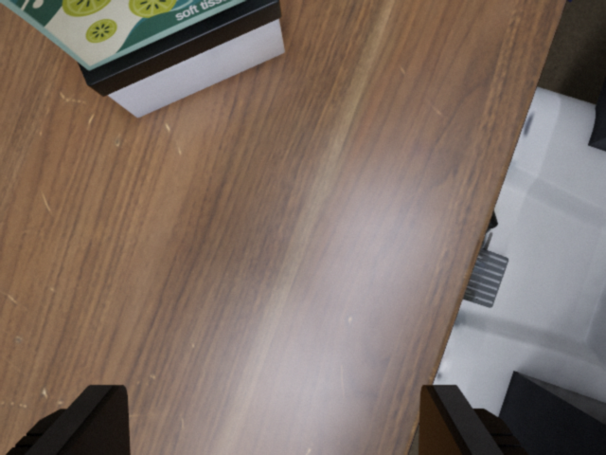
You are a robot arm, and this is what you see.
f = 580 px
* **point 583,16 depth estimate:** 127.4 cm
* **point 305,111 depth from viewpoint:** 39.4 cm
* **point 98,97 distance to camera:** 39.9 cm
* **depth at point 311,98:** 39.4 cm
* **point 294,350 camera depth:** 38.6 cm
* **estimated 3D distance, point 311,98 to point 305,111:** 1.0 cm
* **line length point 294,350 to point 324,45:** 20.6 cm
